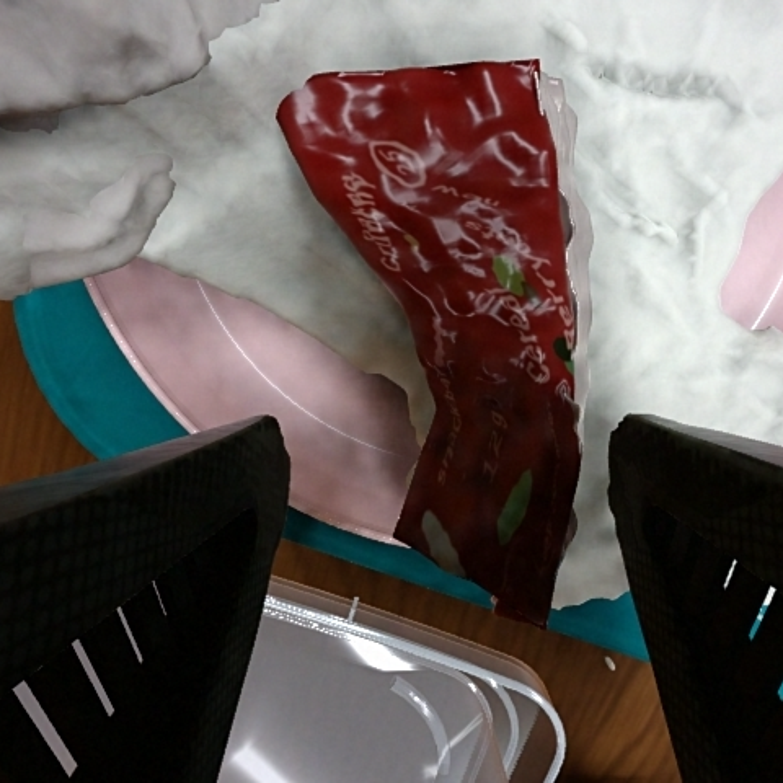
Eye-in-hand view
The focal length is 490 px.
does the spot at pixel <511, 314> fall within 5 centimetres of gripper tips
Yes
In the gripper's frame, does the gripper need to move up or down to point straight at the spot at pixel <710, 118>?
Up
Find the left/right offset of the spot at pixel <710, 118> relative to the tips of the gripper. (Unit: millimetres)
Right by 53 millimetres
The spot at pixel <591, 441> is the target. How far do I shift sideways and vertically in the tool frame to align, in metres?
Right by 0.034 metres, then down by 0.017 metres
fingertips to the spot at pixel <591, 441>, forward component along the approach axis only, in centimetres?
Roughly 2.8 centimetres
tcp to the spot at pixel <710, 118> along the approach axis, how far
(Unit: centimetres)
Roughly 4.7 centimetres
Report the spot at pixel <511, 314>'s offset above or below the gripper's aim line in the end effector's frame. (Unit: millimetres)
Up by 18 millimetres
